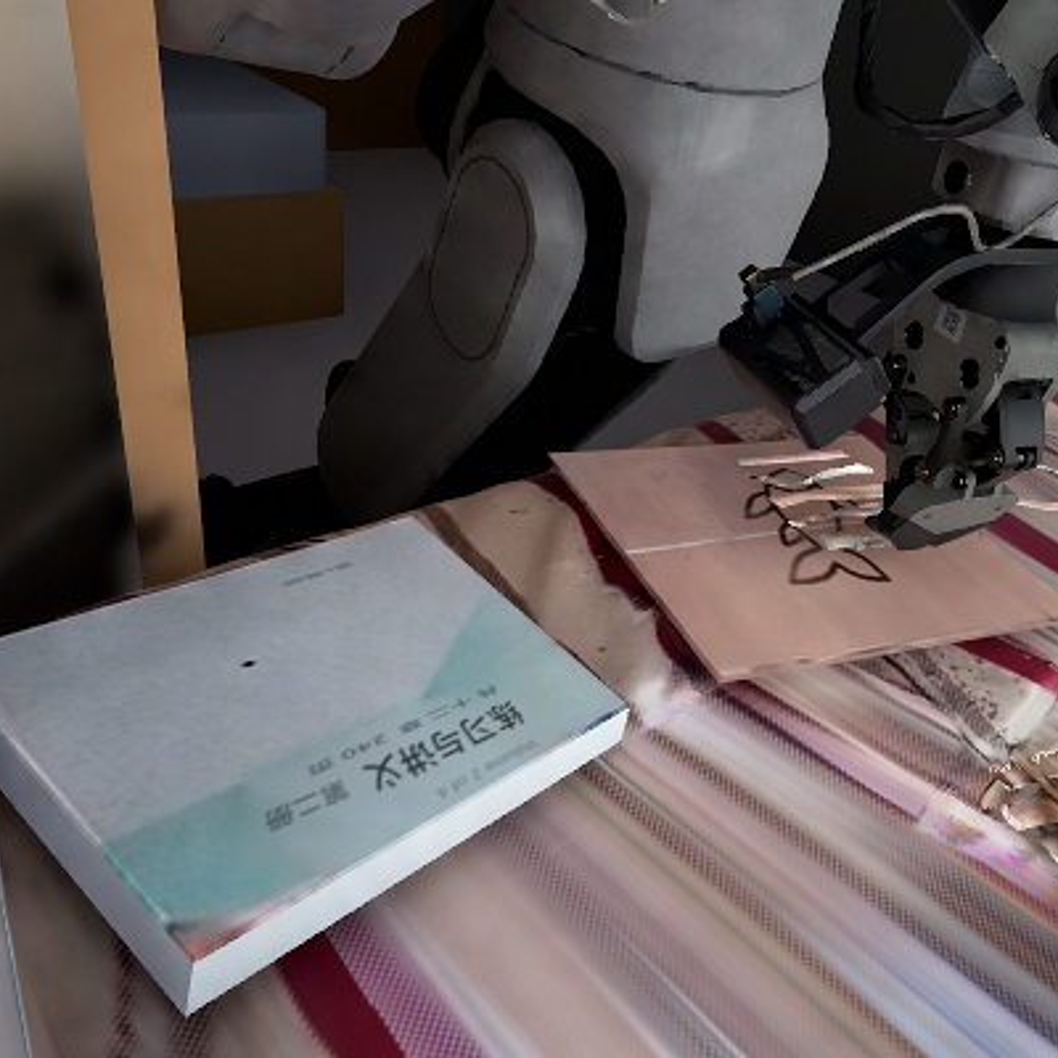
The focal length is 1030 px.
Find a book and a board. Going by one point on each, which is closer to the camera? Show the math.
Book: at (289, 784), depth: about 31.9 cm
Board: at (715, 522), depth: about 51.5 cm
Depths: 31.9 < 51.5
Closer to the camera: book
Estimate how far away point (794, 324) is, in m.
0.39
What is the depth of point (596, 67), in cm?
62.4
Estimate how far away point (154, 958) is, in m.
0.28
